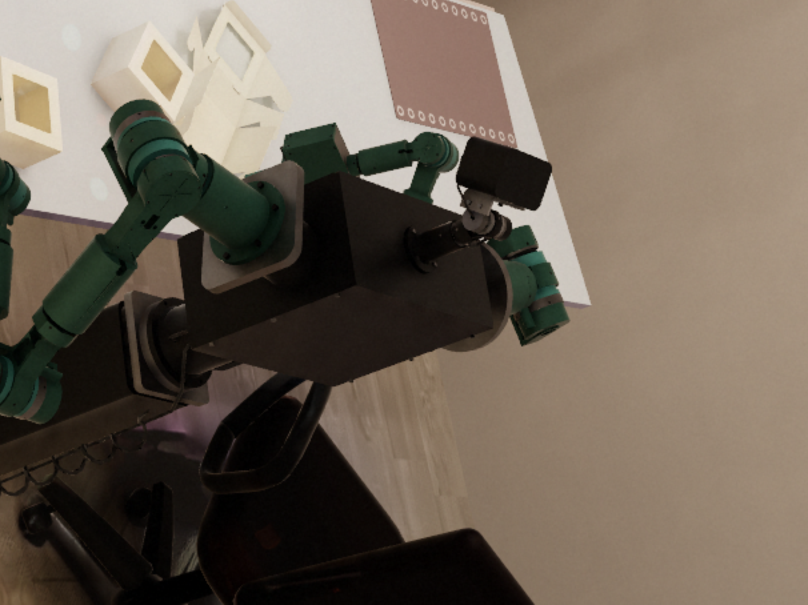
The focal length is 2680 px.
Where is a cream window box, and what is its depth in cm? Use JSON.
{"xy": [150, 53], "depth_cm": 425.1}
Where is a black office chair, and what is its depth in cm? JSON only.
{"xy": [335, 531], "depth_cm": 497.2}
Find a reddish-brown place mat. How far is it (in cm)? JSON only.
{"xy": [436, 92], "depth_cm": 511.2}
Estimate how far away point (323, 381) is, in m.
3.811
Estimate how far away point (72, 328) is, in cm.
333.6
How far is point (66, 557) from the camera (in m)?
5.055
